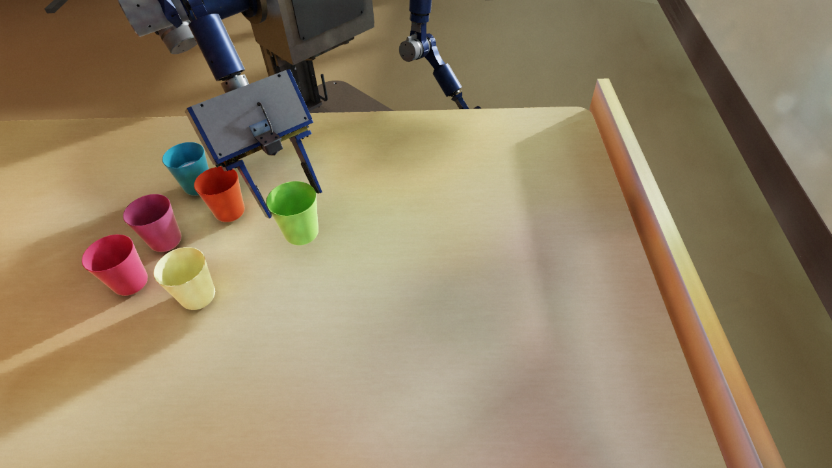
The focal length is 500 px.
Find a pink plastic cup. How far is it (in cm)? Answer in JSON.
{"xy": [128, 273], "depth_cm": 80.3}
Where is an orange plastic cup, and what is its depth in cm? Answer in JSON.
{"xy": [227, 206], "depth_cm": 90.8}
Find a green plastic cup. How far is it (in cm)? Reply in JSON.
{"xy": [285, 201], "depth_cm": 81.1}
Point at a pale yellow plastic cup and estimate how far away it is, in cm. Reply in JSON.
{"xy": [197, 284], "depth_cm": 76.9}
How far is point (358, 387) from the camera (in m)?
0.724
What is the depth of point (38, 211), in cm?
98.6
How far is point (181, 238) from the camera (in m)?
0.927
